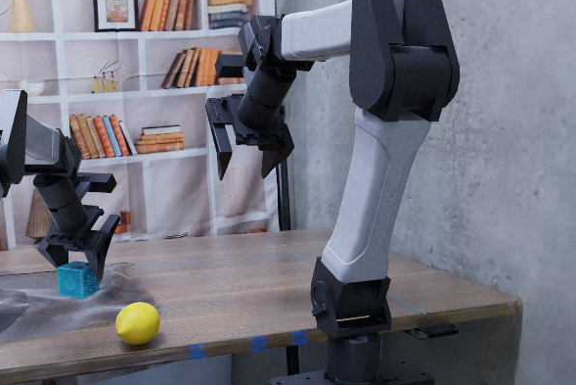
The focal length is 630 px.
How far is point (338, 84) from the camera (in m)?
1.70
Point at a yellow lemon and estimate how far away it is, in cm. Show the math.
Position in the image: (130, 319)
Edges: (122, 339), (153, 307)
Apparent size = sqrt((153 - 122)**2 + (339 - 307)**2) = 45 px
Physical size ~ 6.5 cm
Depth = focal length * physical size / apparent size = 630 * 6.5 / 45 = 91.0 cm
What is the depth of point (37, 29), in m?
1.46
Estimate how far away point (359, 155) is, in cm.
68.4
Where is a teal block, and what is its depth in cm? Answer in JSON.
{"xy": [73, 285], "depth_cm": 113.3}
